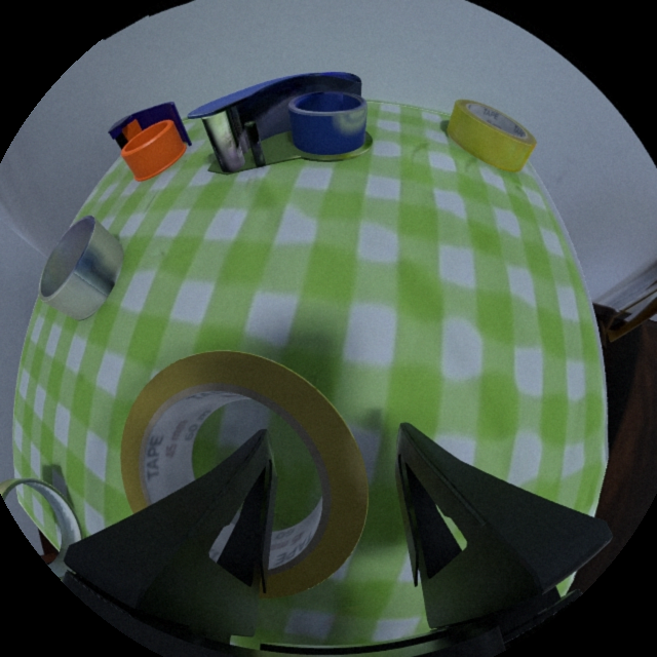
how far ahead along the gripper direction is the blue tape dispenser at pixel column 317, row 106
In cm, please. Tell me briefly. 19 cm.
Please report the distance between the fingertips and the surface at column 237, row 95. In cm, please. Tell me briefly. The fingertips are 26 cm from the surface at column 237, row 95.
What is the separation between the fingertips and the tape roll at pixel column 84, row 255? In cm, please. Tell me briefly. Roughly 21 cm.
